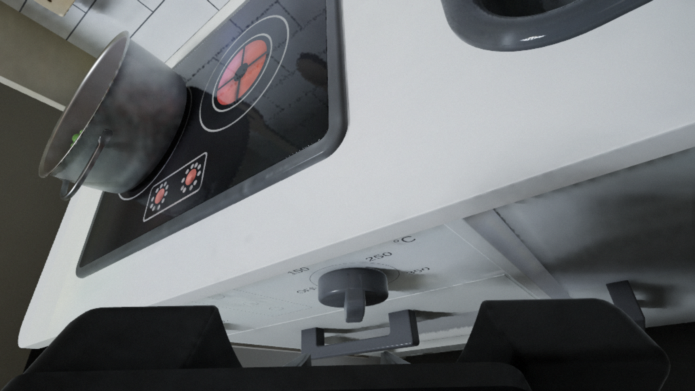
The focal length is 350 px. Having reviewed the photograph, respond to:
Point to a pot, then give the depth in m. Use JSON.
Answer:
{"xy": [148, 106], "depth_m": 0.240}

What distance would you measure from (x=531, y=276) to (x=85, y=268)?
0.317m

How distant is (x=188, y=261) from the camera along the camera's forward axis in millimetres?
195

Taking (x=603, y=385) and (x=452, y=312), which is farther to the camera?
(x=452, y=312)

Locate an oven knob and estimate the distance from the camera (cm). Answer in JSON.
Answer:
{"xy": [364, 284], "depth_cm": 18.2}

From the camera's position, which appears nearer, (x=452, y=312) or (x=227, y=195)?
(x=227, y=195)

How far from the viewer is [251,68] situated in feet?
0.755

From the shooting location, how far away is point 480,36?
0.408ft

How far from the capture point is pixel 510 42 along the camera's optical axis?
0.117 meters

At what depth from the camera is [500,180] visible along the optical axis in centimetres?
10.4

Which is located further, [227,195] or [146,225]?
[146,225]

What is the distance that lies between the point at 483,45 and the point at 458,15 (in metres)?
0.019

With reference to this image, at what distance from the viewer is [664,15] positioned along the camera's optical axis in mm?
94

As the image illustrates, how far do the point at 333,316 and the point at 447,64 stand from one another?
0.750 feet

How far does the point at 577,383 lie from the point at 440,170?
0.080 meters

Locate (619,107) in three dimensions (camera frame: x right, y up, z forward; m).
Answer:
(0.071, 0.023, 0.092)

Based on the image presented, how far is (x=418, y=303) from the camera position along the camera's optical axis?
0.270m

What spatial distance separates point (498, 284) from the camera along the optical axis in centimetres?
23.4

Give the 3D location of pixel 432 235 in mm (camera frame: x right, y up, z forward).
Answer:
(38, -18, 156)
